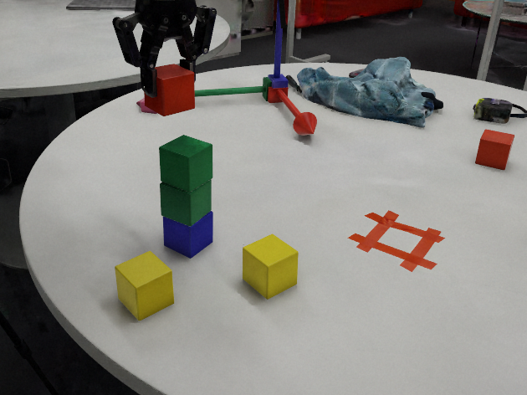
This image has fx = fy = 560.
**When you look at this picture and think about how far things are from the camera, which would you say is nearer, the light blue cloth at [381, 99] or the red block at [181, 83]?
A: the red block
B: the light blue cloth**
A

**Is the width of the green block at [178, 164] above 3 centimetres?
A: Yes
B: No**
A

